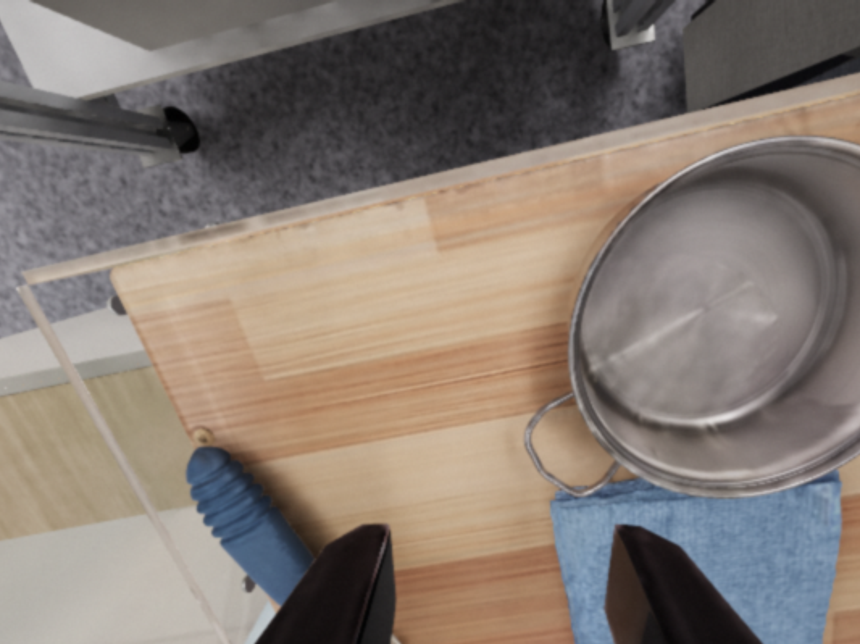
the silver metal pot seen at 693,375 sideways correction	right by 67 mm
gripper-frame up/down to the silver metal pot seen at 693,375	up by 15 mm
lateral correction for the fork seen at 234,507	left
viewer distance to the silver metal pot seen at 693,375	140 mm
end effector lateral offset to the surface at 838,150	right by 77 mm
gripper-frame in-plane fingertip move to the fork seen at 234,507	left by 91 mm, down by 30 mm
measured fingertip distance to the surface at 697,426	94 mm
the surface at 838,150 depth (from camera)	93 mm
